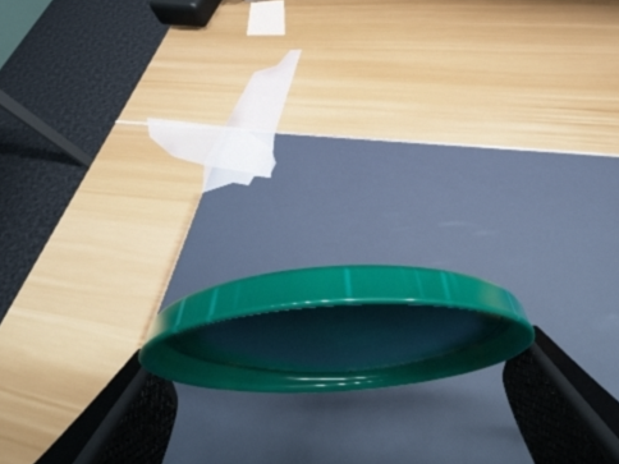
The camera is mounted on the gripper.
the power brick near [186, 1] horizontal offset from tool tip	11.2 cm left.
distance camera to the power brick near [186, 1]	29.9 cm.
